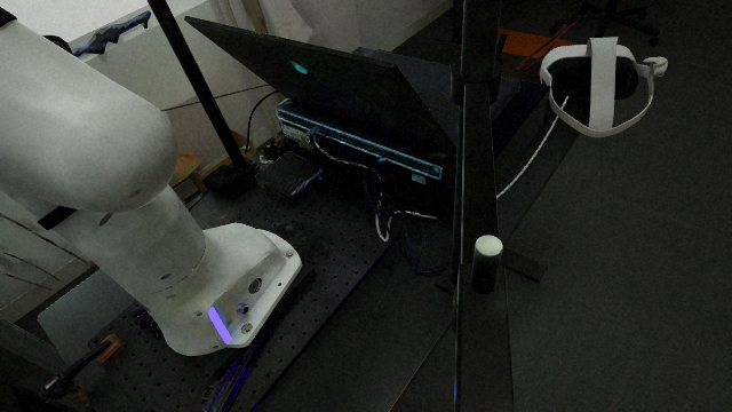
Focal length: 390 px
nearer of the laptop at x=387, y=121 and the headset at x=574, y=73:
The laptop
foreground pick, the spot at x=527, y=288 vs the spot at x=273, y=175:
The spot at x=273, y=175
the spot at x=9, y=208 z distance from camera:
5 ft
